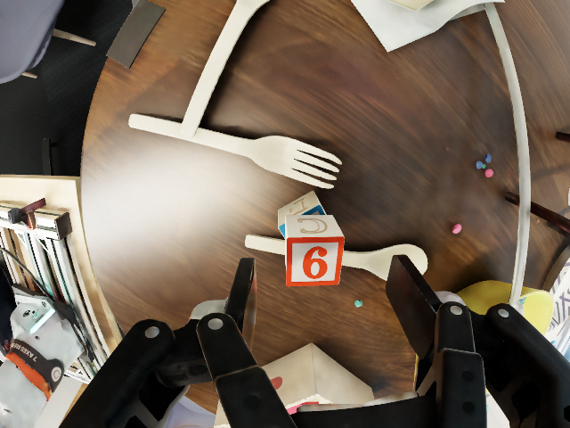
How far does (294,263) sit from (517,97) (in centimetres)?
19.1

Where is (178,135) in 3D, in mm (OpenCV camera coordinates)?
(-70, -52, 162)

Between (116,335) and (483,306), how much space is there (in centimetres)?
64.9

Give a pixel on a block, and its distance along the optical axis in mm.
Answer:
[305, 237], 129 mm

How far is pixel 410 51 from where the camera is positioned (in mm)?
147

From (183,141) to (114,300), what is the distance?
18.0 centimetres

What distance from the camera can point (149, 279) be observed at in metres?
0.213

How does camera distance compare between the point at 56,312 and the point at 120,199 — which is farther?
the point at 56,312

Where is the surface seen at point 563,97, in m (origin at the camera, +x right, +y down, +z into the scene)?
(0.283, -0.118, 0.145)

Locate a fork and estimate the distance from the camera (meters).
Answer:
(281, 155), 0.173 meters

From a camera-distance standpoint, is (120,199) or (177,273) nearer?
(120,199)

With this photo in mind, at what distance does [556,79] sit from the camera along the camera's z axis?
5.50 inches

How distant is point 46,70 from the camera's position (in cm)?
97.7

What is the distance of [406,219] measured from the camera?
0.631 ft

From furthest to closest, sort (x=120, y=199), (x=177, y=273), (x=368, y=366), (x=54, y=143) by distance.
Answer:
1. (x=54, y=143)
2. (x=368, y=366)
3. (x=177, y=273)
4. (x=120, y=199)

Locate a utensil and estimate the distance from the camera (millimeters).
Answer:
[209, 77], 144 millimeters

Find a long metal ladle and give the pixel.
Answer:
[519, 268]

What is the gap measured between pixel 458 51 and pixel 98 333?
0.729 m

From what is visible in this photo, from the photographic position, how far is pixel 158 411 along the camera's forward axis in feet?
0.196

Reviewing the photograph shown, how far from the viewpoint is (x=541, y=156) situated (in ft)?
0.556

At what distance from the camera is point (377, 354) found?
0.250m
